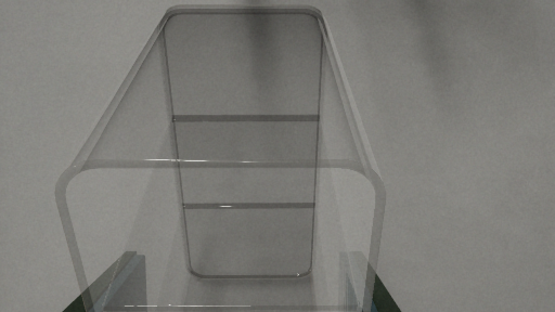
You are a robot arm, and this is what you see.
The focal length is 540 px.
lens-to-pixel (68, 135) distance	0.28 m.
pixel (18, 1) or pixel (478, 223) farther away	Pixel (18, 1).
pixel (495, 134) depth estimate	0.28 m.
